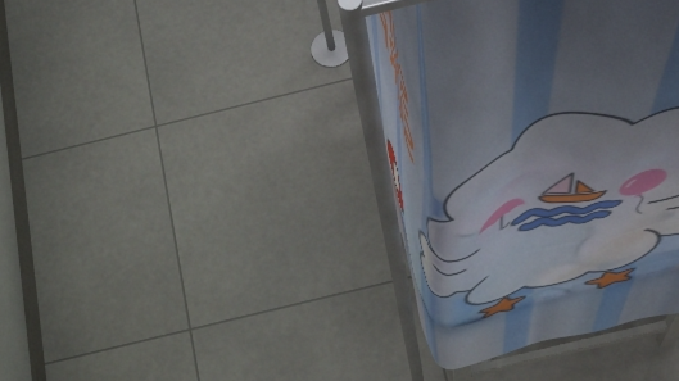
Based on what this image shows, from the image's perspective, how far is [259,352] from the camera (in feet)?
9.562

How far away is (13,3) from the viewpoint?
3424 millimetres

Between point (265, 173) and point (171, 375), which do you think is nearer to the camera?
point (171, 375)

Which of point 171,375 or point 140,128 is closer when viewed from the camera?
point 171,375

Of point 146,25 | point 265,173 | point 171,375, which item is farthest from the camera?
point 146,25

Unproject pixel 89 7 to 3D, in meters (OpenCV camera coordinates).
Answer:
(-0.731, -0.536, 3.389)

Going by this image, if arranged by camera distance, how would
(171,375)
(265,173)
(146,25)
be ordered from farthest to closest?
(146,25) > (265,173) > (171,375)

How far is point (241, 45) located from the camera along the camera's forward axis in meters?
3.280

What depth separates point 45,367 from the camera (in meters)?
2.958

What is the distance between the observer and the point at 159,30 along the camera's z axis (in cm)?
333.0

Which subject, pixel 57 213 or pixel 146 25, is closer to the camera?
pixel 57 213

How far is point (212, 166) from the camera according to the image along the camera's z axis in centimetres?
313.8

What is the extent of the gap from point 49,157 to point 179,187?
1.276 feet

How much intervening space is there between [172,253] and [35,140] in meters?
0.542

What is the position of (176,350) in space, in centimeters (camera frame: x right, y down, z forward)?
(-41.3, 40.7, 293.9)

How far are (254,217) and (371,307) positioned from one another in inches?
15.75

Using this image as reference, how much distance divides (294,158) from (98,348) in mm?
716

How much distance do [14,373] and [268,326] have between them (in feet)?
2.069

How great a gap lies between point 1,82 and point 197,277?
0.803m

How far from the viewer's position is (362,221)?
3.027 meters

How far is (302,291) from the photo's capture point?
296.7cm

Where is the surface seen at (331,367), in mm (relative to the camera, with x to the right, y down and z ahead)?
(-19, 439, 2879)

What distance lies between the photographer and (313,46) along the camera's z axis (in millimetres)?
3242
